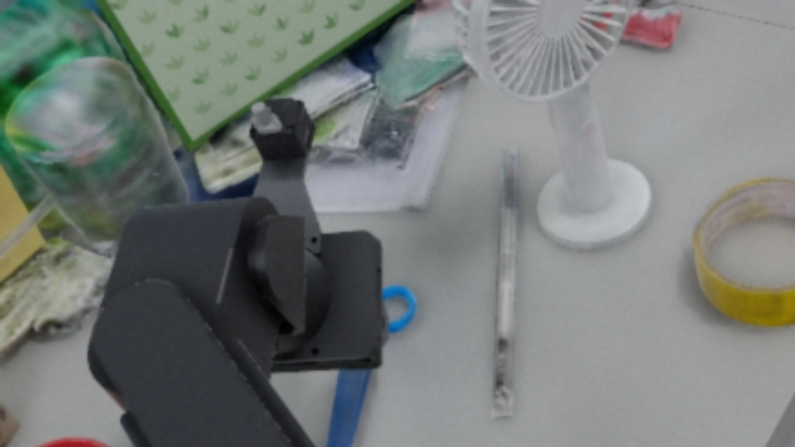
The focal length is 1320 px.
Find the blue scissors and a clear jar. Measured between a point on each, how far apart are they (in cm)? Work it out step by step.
Blue scissors: pixel (347, 409), depth: about 77.0 cm
Clear jar: pixel (128, 163), depth: about 85.3 cm
Difference in the image plane: about 21.1 cm
Depth difference = 85.3 - 77.0 = 8.3 cm
Distance = sqrt(difference in the image plane^2 + depth difference^2) = sqrt(21.1^2 + 8.3^2) = 22.7 cm
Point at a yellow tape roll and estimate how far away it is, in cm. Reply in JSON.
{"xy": [770, 194], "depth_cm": 78.4}
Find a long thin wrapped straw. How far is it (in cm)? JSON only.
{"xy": [509, 269], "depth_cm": 81.5}
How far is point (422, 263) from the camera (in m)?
0.842
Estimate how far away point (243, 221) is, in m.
0.576
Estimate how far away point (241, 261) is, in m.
0.571
